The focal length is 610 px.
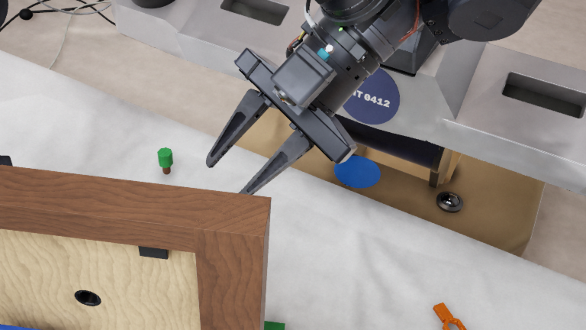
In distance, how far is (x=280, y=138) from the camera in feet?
3.396

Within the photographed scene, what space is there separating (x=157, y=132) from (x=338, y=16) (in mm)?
458

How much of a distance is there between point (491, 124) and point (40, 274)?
504 mm

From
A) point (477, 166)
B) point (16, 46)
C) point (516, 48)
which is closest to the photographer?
point (477, 166)

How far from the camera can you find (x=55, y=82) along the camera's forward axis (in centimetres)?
88.7

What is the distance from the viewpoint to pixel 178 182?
29.80 inches

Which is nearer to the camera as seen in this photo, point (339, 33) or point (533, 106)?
point (339, 33)

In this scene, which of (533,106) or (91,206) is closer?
(91,206)

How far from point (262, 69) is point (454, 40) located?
141 millimetres

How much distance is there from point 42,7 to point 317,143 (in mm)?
1641

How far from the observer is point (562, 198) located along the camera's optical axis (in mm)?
1360

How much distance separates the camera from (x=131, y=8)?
32.08 inches

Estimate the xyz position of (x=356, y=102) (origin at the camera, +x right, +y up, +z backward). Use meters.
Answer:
(0.077, 0.075, -0.732)

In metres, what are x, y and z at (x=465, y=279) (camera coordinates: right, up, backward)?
(0.192, -0.127, -0.676)

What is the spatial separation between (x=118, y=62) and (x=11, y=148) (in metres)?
0.911

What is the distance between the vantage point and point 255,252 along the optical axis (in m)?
0.312

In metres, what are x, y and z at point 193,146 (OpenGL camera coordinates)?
(-0.133, 0.025, -0.809)

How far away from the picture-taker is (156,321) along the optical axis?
1.277 ft

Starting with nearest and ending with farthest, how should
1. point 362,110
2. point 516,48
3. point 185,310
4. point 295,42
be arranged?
point 185,310, point 295,42, point 362,110, point 516,48

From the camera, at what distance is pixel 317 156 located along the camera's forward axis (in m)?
1.008

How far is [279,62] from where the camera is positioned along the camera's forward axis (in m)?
0.760

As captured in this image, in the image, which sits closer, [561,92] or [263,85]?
[263,85]

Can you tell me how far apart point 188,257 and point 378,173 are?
2.224ft
